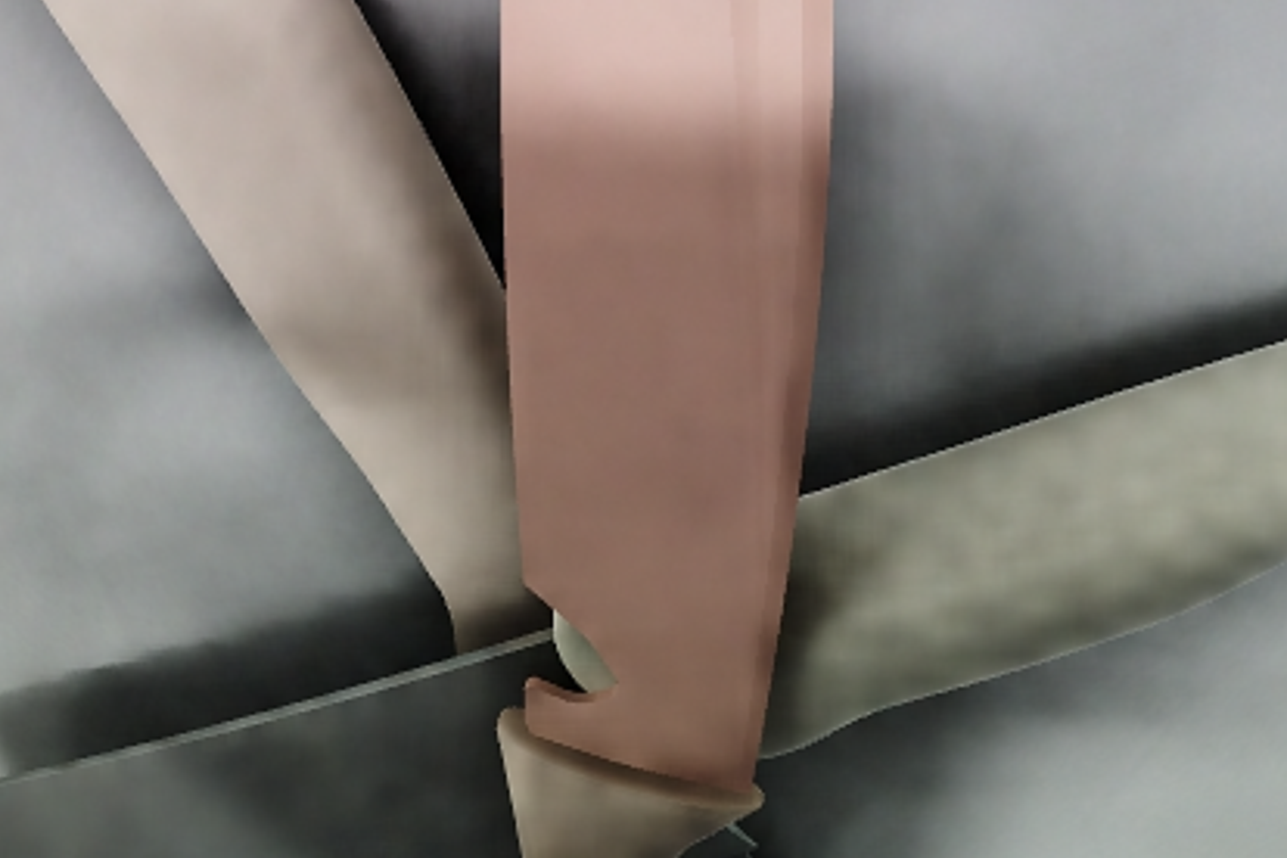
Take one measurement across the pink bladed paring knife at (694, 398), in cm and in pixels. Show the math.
Physical span ≈ 2.0 cm
Edges: (510, 398), (811, 399)
Span in the image = √((811 - 510)² + (399 - 398)²) = 301 px
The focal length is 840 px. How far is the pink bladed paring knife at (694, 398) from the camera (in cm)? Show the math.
Distance = focal length × physical span / span in the image = 840 × 2.0 / 301 = 5.6 cm
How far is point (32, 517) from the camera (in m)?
0.096
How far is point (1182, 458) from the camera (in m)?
0.068
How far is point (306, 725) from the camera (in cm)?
8.7
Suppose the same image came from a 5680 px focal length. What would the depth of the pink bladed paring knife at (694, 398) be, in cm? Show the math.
Distance = focal length × physical span / span in the image = 5680 × 2.0 / 301 = 37.7 cm
